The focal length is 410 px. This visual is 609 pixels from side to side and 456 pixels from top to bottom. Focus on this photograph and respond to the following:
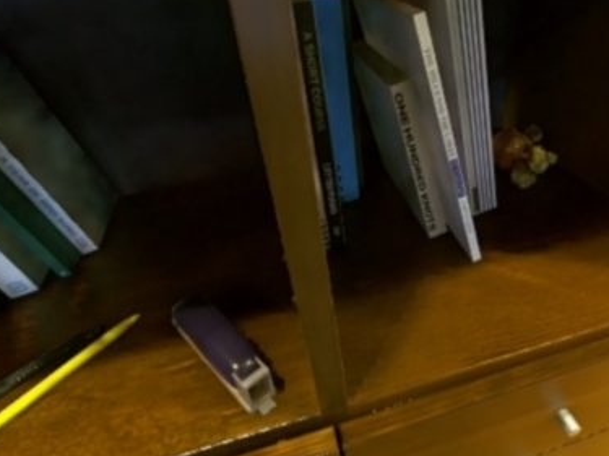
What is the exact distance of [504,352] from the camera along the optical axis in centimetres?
27.1

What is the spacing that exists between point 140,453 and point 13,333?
0.18 metres

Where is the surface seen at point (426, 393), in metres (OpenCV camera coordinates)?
(0.088, 0.115, 0.274)

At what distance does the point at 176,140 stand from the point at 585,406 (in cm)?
50.3

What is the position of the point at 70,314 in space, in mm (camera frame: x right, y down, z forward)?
(-190, 73, 383)

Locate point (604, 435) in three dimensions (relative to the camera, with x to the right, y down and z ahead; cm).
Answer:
(28.5, 19.6, 34.3)

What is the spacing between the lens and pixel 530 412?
11.23 inches

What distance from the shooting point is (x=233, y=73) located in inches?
19.11

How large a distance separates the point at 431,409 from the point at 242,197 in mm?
328

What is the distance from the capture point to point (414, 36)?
9.67 inches

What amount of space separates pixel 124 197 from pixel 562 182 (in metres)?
0.53

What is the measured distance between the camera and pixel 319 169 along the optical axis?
1.155 feet

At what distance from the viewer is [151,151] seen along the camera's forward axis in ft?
1.72

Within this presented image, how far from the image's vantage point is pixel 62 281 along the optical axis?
42.3 centimetres

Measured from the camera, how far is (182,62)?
0.47 meters

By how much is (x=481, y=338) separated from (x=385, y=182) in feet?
0.81

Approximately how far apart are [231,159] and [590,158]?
43.0 cm

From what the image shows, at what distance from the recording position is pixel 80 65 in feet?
1.52
